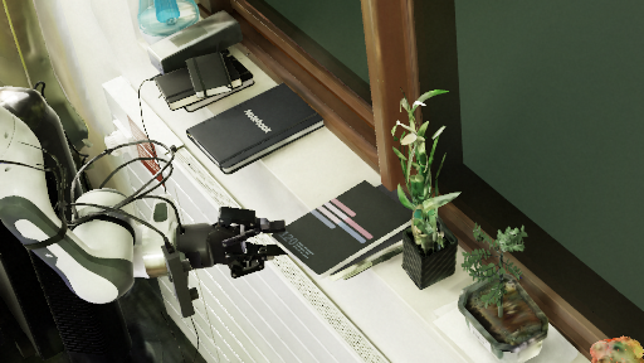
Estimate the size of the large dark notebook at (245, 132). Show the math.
Physical size ≈ 20.9 cm
Endpoints: (205, 153), (305, 103)
Apparent size = √((305 - 205)² + (153 - 103)²) = 112 px
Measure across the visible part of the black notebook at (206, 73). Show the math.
Physical size ≈ 6.8 cm
Endpoints: (191, 78), (226, 67)
Apparent size = √((226 - 191)² + (78 - 67)²) = 37 px
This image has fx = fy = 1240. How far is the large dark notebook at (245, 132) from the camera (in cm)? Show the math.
Distance = focal length × physical size / apparent size = 1240 × 20.9 / 112 = 231.4 cm
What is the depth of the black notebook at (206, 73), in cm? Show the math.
Distance = focal length × physical size / apparent size = 1240 × 6.8 / 37 = 227.9 cm
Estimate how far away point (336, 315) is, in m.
2.12
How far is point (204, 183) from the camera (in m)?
2.42
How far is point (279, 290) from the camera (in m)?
2.24
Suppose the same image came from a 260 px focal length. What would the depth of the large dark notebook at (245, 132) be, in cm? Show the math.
Distance = focal length × physical size / apparent size = 260 × 20.9 / 112 = 48.5 cm
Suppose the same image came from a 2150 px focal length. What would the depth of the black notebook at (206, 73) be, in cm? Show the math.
Distance = focal length × physical size / apparent size = 2150 × 6.8 / 37 = 395.1 cm
